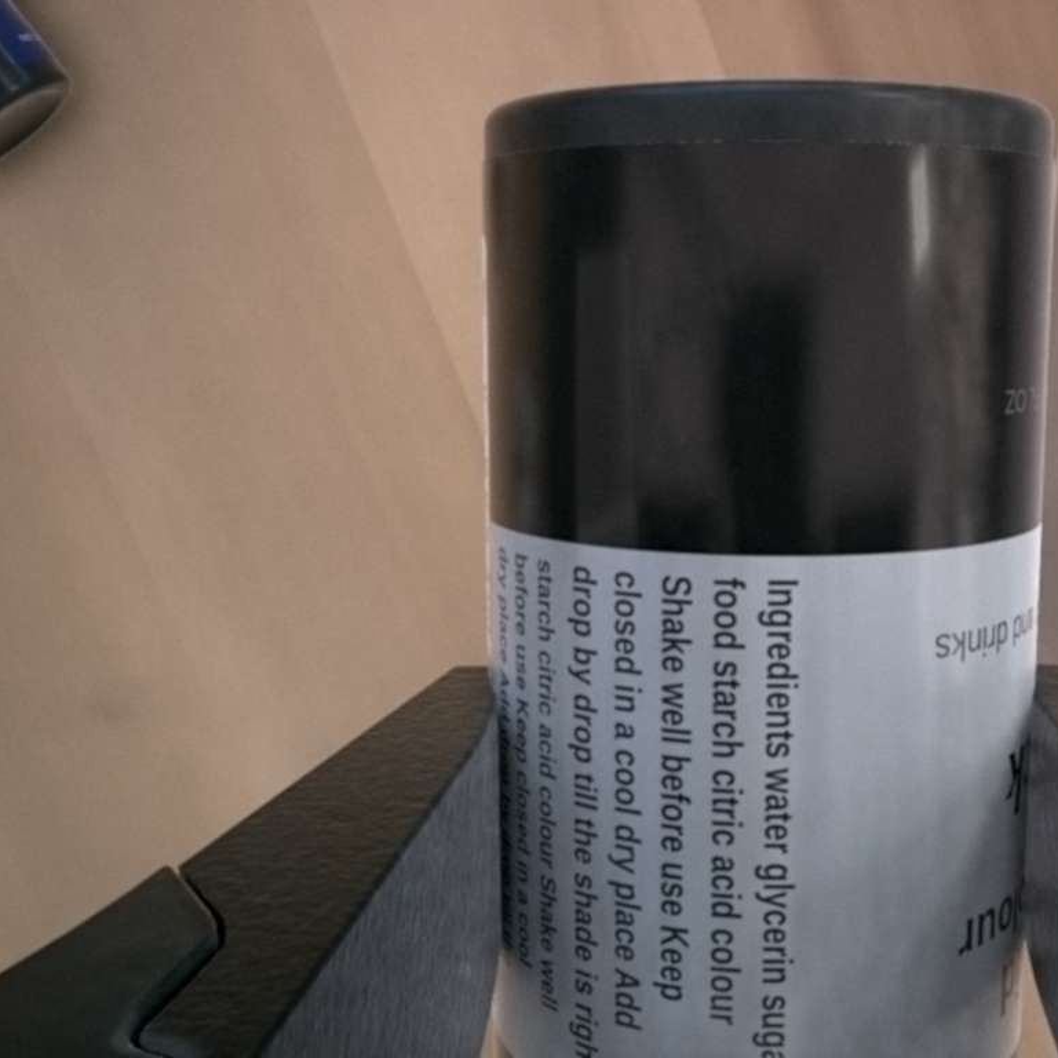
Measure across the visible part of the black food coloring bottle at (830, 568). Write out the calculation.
Physical size ≈ 3.3 cm
Edges: (486, 568), (1038, 568)
Size in the image = 1038 - 486 = 552 px
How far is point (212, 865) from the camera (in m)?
0.074
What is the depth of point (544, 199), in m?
0.088
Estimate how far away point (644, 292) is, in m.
0.085
